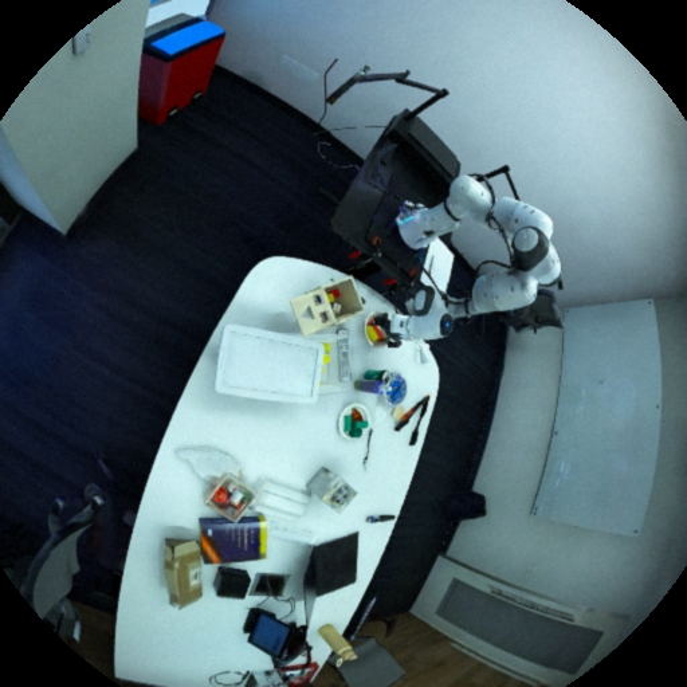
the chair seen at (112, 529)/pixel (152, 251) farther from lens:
pixel (152, 251)
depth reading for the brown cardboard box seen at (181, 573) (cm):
59
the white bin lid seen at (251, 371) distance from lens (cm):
78
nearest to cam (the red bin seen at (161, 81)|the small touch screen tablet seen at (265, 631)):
small touch screen tablet
